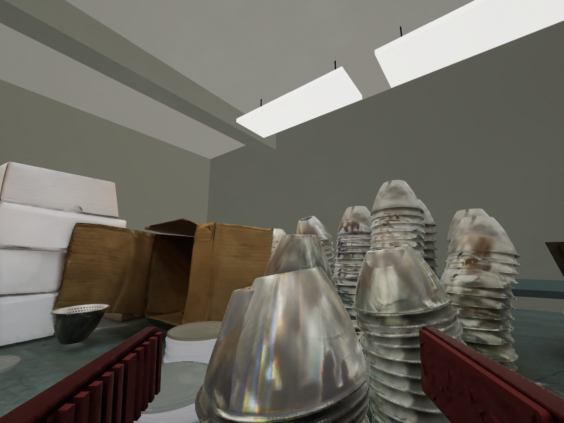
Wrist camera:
**Determine the distance from the spot at pixel [324, 380] to the truncated cone at [319, 367].**
Estimated: 0.004 m.

**Let me know the depth of the truncated cone at [319, 367].**
Approximately 0.089 m.

**Which of the spot at pixel [324, 380] and the spot at pixel [85, 190] is at the front, depth-wise?**
The nearer one is the spot at pixel [324, 380].

**Assess if the spot at pixel [472, 306] is at a larger distance from the camera than the spot at pixel [56, 237]. (yes/no)**
No

**How much distance separates the camera from the spot at pixel [357, 395]?**
I'd say 0.096 m.

**What distance separates the spot at pixel [318, 364] from the camera?**
0.089 m.

